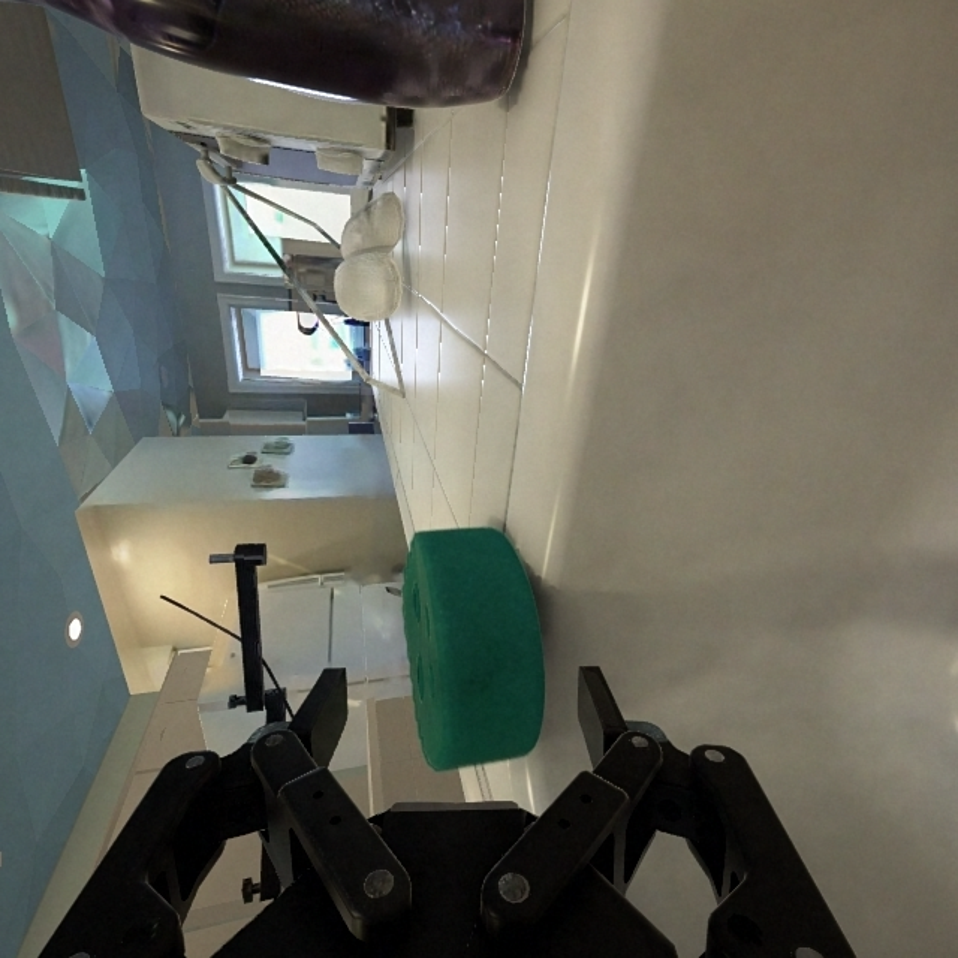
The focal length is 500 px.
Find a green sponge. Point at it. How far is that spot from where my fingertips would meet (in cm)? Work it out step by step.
Where the fingertips would meet: pixel (463, 673), depth: about 19.5 cm
Green sponge: pixel (478, 568), depth: about 18.9 cm
Forward = object depth - fingertip depth = 18.9 - 19.5 = -0.6 cm
Right of the fingertips: about 0.6 cm
Down from the fingertips: about -4.2 cm
Distance = sqrt(forward^2 + right^2 + down^2) = sqrt((-0.6)^2 + 0.6^2 + (-4.2)^2) = 4.3 cm
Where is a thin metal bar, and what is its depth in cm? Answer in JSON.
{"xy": [359, 368], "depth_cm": 55.2}
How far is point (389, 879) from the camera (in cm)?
9.3
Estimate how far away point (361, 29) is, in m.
0.15
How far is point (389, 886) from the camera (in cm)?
9.1
